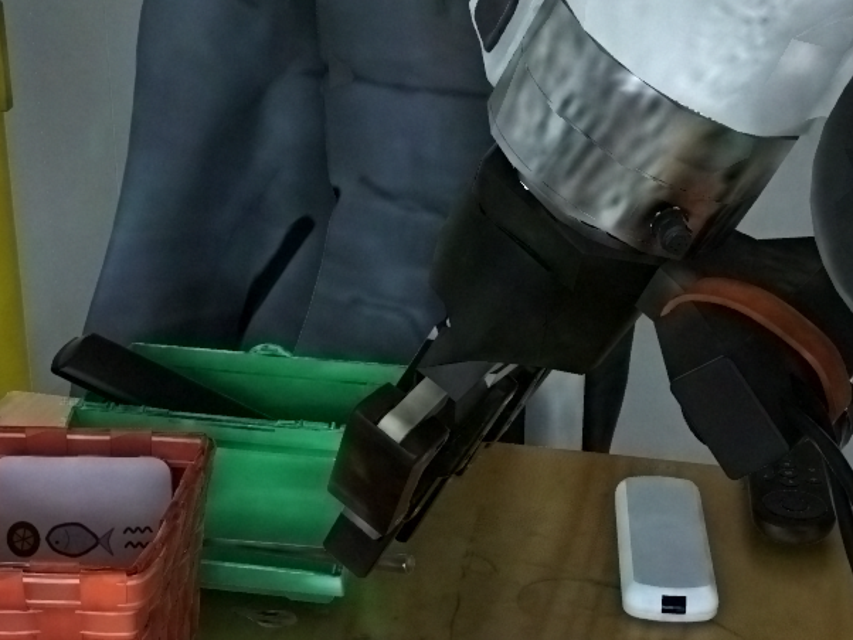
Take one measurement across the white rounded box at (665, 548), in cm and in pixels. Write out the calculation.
Real size ≈ 3.9 cm
Edges: (619, 552), (708, 546)
Apparent size = sqrt((708 - 619)^2 + (552 - 546)^2) = 89 px
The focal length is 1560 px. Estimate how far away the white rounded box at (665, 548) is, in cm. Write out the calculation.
Depth = focal length * real size / apparent size = 1560 * 3.9 / 89 = 68.4 cm
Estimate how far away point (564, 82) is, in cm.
44.7
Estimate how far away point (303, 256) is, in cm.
96.0
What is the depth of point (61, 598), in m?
0.499
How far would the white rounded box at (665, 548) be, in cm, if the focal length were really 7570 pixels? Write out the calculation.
Depth = focal length * real size / apparent size = 7570 * 3.9 / 89 = 331.7 cm
